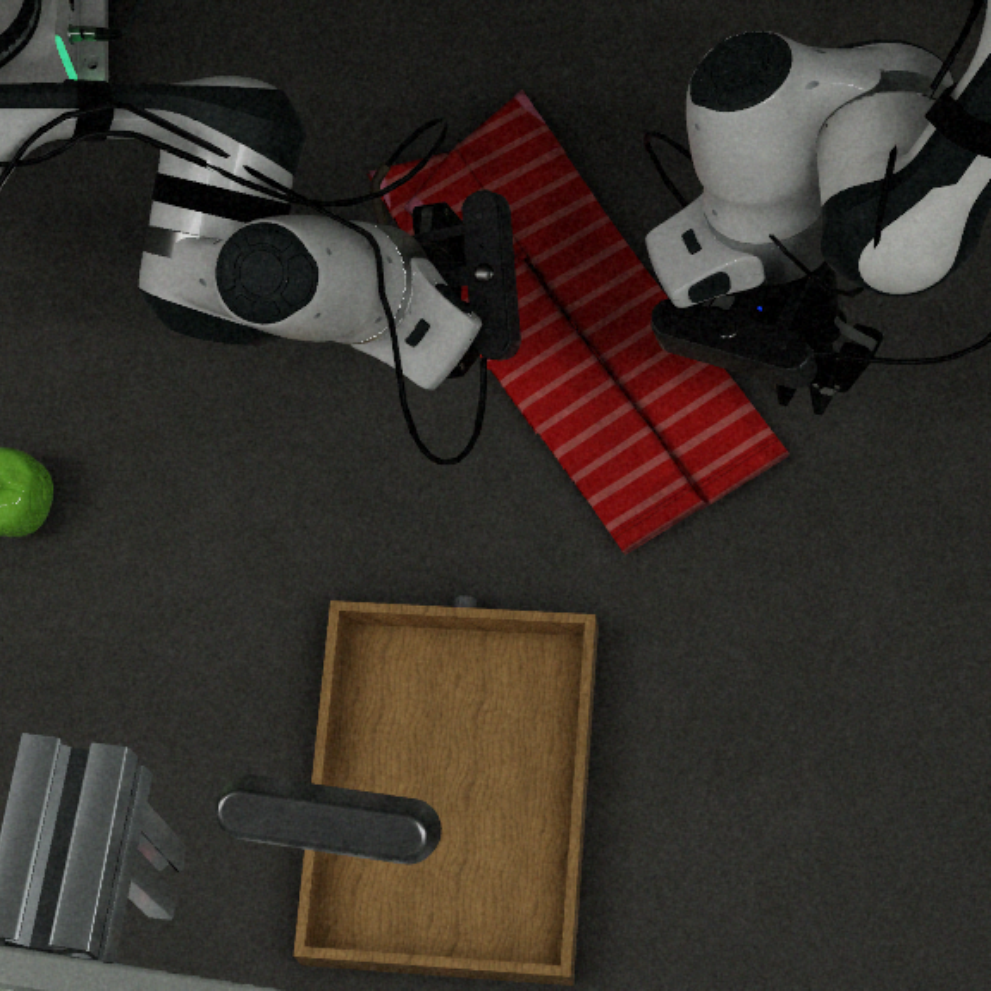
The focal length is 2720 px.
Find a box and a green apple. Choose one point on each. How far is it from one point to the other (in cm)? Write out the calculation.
Box: pixel (415, 721), depth ≈ 216.9 cm
Green apple: pixel (2, 475), depth ≈ 221.5 cm
Offset in the image plane ≈ 38.8 cm
Depth offset = 221.5 - 216.9 = 4.6 cm
Distance = √(offset in the image plane² + depth offset²) = √(38.8² + 4.6²) = 39.1 cm
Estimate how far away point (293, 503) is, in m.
2.253
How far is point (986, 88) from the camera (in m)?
1.673
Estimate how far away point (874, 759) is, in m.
2.109
